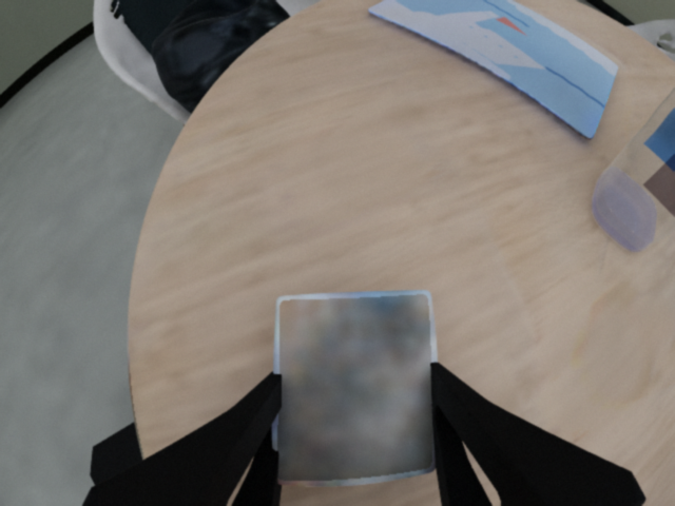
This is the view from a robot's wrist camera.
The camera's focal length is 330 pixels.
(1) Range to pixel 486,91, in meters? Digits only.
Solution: 0.231
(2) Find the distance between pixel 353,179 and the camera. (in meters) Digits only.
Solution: 0.200
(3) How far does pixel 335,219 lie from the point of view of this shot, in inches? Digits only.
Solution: 7.5
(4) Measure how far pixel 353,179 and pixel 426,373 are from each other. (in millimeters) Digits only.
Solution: 132
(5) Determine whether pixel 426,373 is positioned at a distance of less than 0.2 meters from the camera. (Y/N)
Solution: Y.
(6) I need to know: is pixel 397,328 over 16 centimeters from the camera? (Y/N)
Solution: N.
